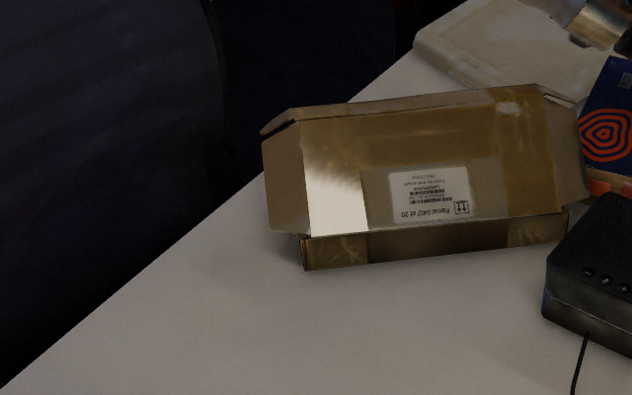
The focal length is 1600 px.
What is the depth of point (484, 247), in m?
1.562
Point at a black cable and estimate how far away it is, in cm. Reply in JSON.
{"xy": [579, 360], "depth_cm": 145.1}
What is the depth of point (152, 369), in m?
1.479
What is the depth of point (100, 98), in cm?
176.6
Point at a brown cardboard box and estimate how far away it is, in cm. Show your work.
Location: (415, 167)
Opposite edges: (265, 193), (583, 156)
Apparent size = sqrt((583 - 265)^2 + (193 - 156)^2) = 320 px
True size: about 31.2 cm
Distance = focal length * true size / apparent size = 1600 * 31.2 / 320 = 156.0 cm
